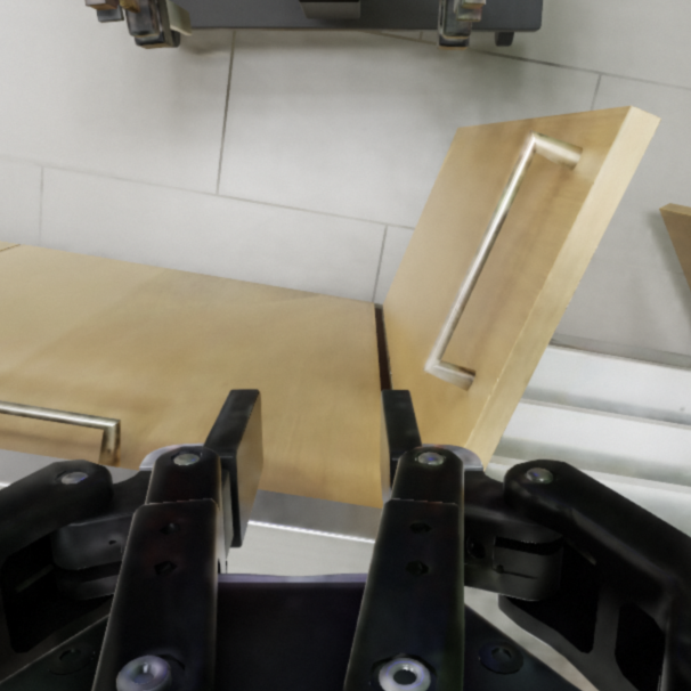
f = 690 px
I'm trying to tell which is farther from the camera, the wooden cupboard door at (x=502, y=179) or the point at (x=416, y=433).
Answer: The wooden cupboard door at (x=502, y=179) is the farther one.
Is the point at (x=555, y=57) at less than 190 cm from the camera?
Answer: yes
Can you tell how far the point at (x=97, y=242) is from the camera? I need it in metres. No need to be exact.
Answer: Roughly 1.23 m from the viewpoint.
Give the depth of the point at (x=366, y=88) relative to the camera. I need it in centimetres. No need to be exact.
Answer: The camera is 115 cm from the point at (x=366, y=88).
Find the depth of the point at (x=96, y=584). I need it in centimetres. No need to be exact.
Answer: Around 12 cm.
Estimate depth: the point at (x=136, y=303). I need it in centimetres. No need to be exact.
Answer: Roughly 90 cm from the viewpoint.
